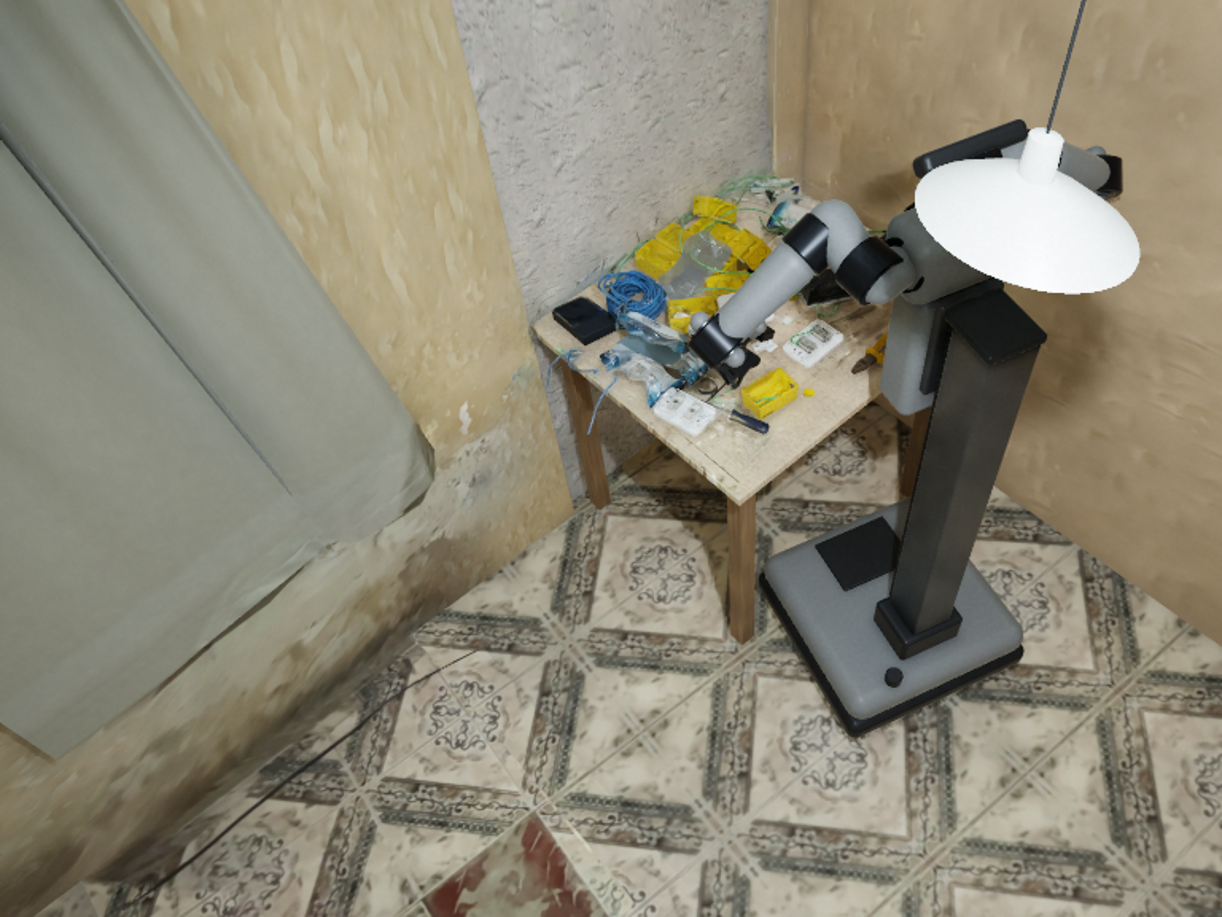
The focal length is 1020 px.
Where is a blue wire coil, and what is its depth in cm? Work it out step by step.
Position in the image: (640, 284)
Endpoints: (606, 304), (660, 286)
Apparent size = √((660 − 606)² + (304 − 286)²) = 57 px
Real size ≈ 13.3 cm
Depth = focal length × real size ÷ apparent size = 1020 × 13.3 ÷ 57 = 238.0 cm
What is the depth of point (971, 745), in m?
2.451
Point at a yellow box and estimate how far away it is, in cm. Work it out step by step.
Position in the image: (764, 386)
Endpoints: (747, 407), (793, 378)
Apparent size = √((793 − 747)² + (407 − 378)²) = 54 px
Real size ≈ 11.7 cm
Depth = focal length × real size ÷ apparent size = 1020 × 11.7 ÷ 54 = 221.0 cm
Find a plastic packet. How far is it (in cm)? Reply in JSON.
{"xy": [656, 390], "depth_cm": 223.1}
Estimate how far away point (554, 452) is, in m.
2.733
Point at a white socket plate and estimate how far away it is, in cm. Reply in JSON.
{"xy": [801, 352], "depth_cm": 226.2}
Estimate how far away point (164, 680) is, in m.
2.260
